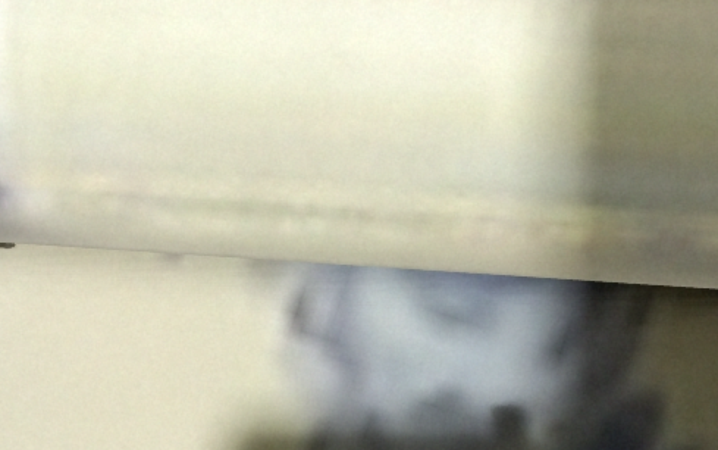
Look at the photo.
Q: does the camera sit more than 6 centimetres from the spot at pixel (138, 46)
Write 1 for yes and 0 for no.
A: 1
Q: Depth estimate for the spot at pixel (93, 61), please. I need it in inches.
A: 3.5 inches
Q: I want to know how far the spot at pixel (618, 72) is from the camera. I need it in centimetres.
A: 8.9 centimetres
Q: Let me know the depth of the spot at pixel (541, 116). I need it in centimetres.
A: 8.9 centimetres
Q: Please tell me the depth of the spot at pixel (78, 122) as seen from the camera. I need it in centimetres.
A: 9.0 centimetres
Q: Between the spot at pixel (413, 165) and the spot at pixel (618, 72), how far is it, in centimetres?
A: 1.1 centimetres
